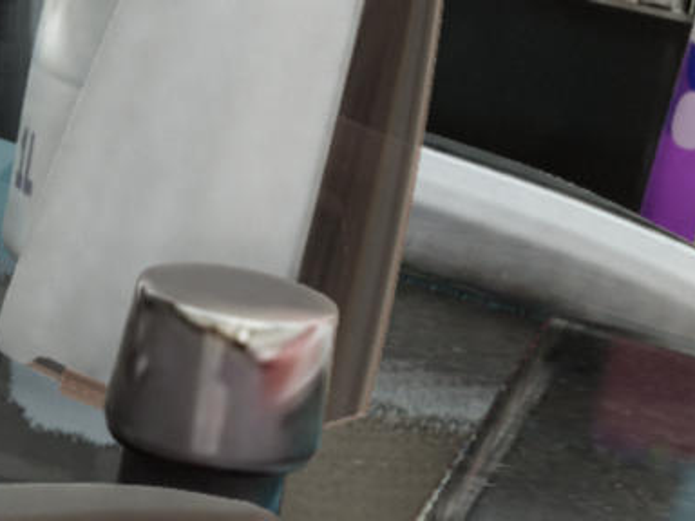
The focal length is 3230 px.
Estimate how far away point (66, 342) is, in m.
0.898
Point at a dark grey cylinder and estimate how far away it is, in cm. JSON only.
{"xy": [221, 388], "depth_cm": 78.5}
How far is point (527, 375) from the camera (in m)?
1.060
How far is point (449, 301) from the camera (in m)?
1.084
